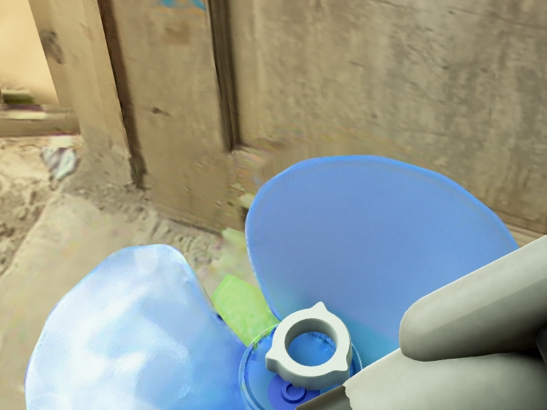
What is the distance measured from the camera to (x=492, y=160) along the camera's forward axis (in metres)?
1.32

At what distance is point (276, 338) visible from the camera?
2.700 feet

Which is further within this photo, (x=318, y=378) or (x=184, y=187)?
(x=184, y=187)

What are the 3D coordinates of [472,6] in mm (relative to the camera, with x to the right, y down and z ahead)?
(169, -169, 1148)

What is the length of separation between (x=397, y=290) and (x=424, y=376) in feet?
1.32

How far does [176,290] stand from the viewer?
905mm

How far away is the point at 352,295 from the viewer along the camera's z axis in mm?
874

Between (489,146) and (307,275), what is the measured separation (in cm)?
47.8

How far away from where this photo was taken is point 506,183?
4.402 ft

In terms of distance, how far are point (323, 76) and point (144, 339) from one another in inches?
19.95

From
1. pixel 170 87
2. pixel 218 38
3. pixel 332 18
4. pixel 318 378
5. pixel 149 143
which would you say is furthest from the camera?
pixel 149 143

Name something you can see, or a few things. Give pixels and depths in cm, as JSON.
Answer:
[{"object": "guard nut", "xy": [327, 322], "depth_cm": 82.7}]

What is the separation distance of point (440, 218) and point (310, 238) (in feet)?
0.29

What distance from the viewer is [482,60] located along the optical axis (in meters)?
1.20

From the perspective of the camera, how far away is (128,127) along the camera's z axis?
156.3 cm

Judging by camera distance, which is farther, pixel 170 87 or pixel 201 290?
pixel 170 87

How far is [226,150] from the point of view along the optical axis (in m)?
1.51

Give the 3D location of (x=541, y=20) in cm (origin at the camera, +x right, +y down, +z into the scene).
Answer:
(22.4, -15.4, 113.1)
